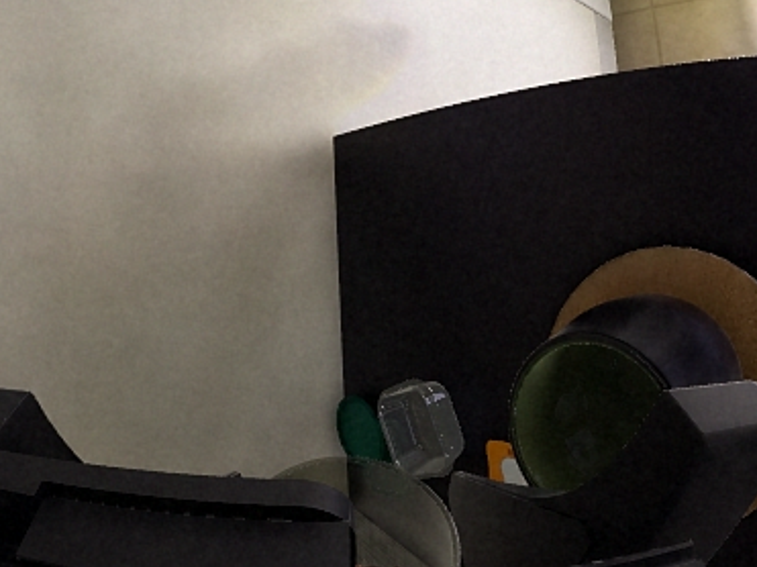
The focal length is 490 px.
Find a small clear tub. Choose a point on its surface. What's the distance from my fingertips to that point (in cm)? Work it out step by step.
Where the fingertips would meet: at (342, 484), depth ≈ 15.5 cm
Small clear tub: at (423, 439), depth ≈ 45.7 cm
Ahead = object depth - fingertip depth = 45.7 - 15.5 = 30.2 cm
Right of the fingertips ≈ 7.5 cm
Down from the fingertips ≈ 7.4 cm
Straight-line distance = √(ahead² + right² + down²) = √(30.2² + 7.5² + 7.4²) = 32.0 cm
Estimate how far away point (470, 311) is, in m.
0.389
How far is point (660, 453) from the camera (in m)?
0.051
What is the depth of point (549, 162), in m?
0.306
